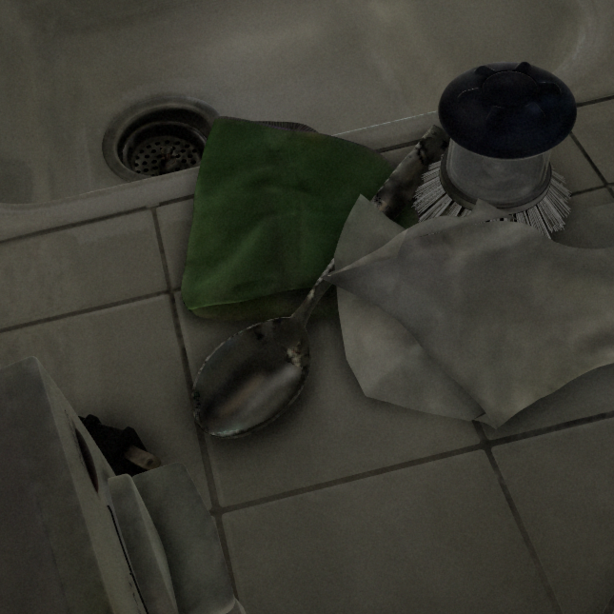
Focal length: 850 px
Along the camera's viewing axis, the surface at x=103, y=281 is 41.4 cm out.
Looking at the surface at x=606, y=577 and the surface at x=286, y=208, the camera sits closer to the surface at x=606, y=577.
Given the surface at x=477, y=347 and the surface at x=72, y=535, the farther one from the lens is the surface at x=477, y=347.
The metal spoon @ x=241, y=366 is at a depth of 37.7 cm.
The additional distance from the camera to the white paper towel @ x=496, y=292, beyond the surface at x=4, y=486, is 22.5 cm.
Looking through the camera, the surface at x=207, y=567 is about 19.3 cm away.
